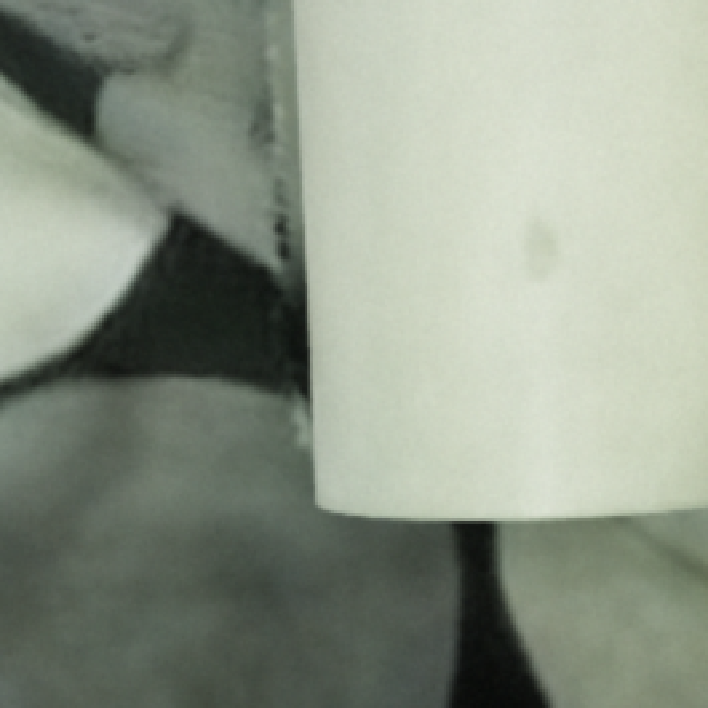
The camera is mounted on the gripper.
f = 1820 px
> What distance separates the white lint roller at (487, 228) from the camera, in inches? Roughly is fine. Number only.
8
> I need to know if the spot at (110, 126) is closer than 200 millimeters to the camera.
No
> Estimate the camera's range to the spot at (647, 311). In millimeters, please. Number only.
212
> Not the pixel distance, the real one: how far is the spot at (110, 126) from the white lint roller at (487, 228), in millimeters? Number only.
72
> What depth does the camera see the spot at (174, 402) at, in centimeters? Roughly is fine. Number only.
26
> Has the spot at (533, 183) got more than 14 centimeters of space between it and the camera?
Yes
